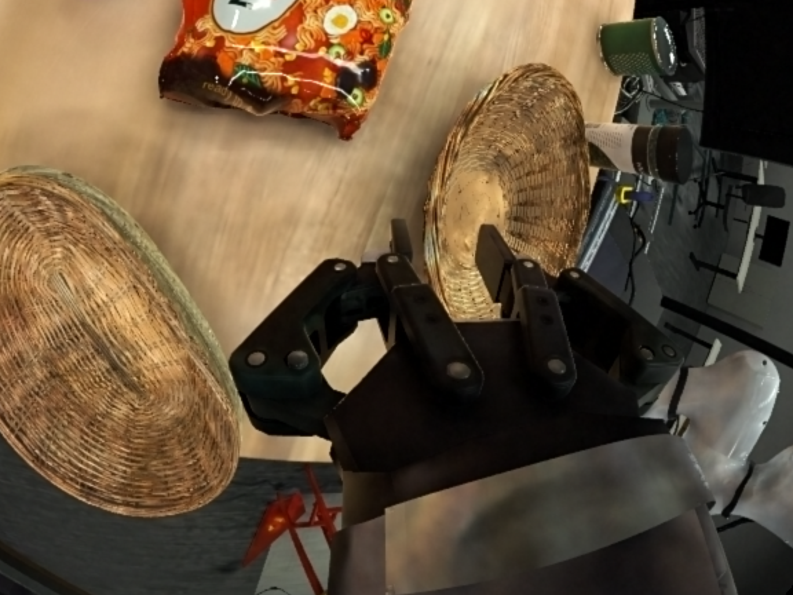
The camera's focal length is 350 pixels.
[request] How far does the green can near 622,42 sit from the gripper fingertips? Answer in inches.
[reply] 13.1
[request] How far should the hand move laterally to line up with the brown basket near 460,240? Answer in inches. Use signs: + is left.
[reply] -1.3
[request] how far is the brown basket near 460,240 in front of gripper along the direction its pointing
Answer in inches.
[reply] 3.8
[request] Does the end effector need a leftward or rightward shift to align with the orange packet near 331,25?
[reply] left
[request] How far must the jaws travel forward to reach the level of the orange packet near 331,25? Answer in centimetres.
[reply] 4.4
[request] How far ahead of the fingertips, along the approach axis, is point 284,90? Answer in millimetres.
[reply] 33
